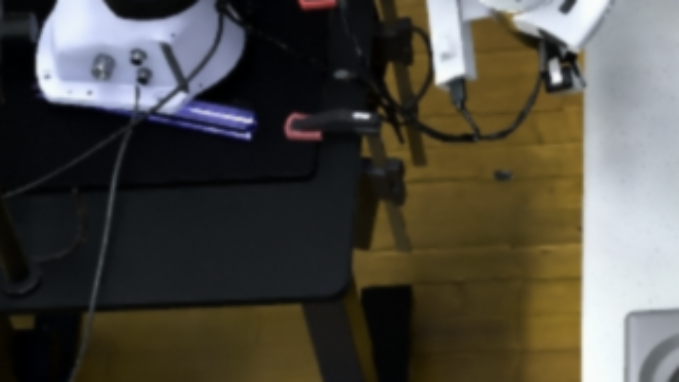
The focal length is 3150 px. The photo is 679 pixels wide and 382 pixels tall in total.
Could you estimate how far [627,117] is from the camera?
320.9cm

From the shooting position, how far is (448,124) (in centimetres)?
438.8

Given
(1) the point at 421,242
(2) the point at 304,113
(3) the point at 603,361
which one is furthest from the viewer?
(1) the point at 421,242

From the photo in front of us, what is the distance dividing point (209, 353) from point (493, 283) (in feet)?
1.283

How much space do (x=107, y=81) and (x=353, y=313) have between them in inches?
19.49

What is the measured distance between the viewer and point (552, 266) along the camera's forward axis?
13.785 ft

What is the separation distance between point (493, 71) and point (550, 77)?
1435 millimetres

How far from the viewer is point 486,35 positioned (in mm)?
4482

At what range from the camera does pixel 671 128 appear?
3.191m

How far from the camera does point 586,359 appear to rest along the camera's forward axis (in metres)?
3.026

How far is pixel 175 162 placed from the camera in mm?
3286

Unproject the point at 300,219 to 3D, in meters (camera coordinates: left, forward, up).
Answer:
(0.040, 3.226, -0.029)

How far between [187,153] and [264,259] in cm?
16.3

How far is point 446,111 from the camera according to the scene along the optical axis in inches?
173.37

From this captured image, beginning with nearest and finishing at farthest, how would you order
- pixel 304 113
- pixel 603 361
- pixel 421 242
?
1. pixel 603 361
2. pixel 304 113
3. pixel 421 242

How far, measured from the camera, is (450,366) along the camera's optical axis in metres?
4.125

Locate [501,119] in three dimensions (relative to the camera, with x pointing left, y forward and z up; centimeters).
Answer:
(-22.6, 437.8, 9.9)

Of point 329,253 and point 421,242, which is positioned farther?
point 421,242

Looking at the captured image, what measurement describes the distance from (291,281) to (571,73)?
38.0cm

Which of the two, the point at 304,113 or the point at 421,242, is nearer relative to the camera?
the point at 304,113

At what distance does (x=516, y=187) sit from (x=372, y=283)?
245 millimetres

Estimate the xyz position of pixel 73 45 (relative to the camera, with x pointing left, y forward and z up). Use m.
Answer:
(0.278, 3.285, 0.152)
